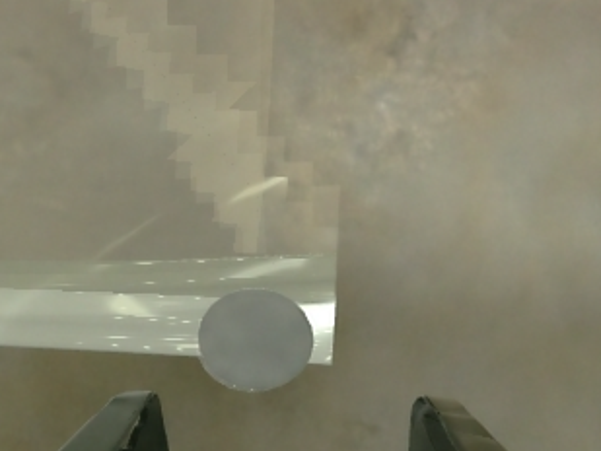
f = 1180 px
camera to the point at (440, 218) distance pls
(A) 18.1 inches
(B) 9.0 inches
(B)
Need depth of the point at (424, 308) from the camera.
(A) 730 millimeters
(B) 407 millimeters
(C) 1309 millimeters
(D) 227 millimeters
(D)
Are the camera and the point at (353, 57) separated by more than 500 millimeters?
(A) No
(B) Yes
(A)
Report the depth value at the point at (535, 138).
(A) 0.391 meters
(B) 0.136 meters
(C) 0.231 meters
(C)
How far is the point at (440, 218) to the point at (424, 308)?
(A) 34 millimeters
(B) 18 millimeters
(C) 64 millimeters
(B)
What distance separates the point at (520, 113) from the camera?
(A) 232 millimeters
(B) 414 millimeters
(A)
